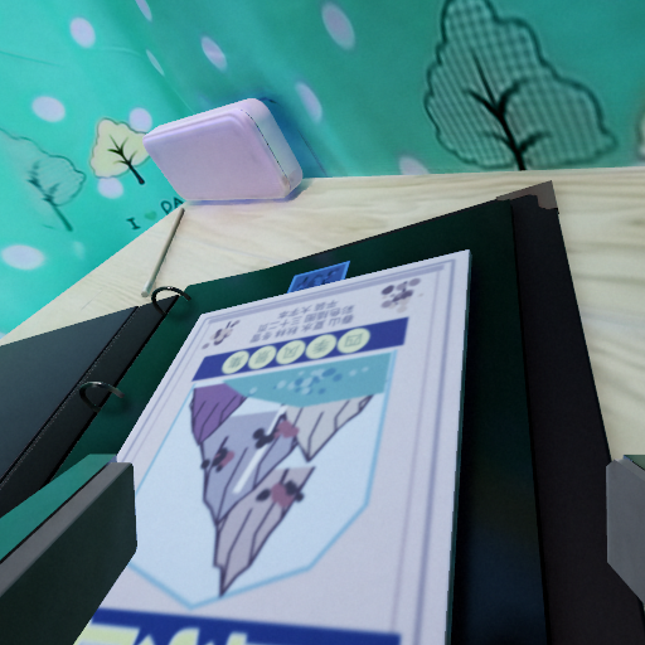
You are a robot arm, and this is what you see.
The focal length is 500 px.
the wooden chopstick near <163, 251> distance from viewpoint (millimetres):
468
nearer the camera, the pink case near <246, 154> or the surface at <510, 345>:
surface at <510, 345>
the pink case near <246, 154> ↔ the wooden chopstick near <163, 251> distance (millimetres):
122
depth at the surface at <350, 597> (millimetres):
129
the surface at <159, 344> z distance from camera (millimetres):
297
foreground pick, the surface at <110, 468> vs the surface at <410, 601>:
surface at <110, 468>
